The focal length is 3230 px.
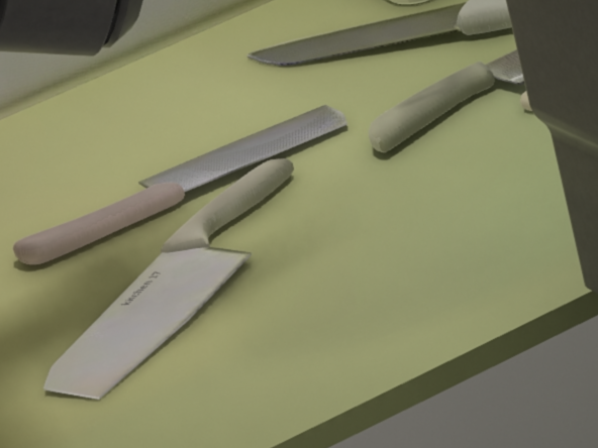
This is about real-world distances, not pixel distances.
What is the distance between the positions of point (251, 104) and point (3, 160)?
7.57 inches

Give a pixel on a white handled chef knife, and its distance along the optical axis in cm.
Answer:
[469,23], 242.4 cm

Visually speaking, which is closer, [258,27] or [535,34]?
[535,34]

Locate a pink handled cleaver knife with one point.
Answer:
(280, 140)

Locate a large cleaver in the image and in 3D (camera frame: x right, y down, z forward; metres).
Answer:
[85,364], at (-0.139, 0.092, 2.103)

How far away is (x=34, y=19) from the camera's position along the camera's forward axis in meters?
1.613

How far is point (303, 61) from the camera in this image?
246.2cm

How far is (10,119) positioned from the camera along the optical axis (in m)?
2.505

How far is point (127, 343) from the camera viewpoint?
2.115 meters

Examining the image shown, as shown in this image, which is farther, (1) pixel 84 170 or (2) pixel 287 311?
(1) pixel 84 170

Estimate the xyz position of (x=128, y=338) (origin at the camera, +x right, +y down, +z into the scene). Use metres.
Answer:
(-0.112, 0.075, 2.121)

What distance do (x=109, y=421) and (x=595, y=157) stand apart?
36.9 centimetres

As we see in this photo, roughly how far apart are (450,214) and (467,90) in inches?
6.87

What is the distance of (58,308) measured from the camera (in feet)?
7.206

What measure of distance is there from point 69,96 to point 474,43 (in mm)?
327

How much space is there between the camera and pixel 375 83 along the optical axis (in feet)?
7.887

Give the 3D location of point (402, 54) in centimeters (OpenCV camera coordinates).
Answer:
(7.8, -12.8, 243.8)

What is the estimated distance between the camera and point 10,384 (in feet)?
6.933

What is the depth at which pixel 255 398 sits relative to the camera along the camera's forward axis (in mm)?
2020

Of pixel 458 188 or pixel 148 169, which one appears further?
pixel 148 169
